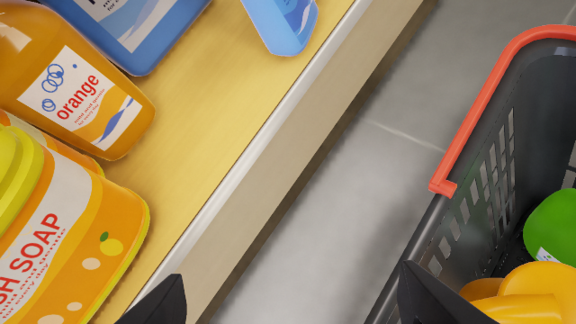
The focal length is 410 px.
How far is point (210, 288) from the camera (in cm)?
35.8
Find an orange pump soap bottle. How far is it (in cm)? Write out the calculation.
Position in the image: (91, 102)
Edge pixels: (42, 129), (87, 40)
Span in the image = sqrt((87 - 42)^2 + (129 - 40)^2) = 100 px
Real span: about 8.4 cm
Distance = focal length * real span / span in the image = 410 * 8.4 / 100 = 34.4 cm
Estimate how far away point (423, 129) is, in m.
0.484
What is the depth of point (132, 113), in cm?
39.6
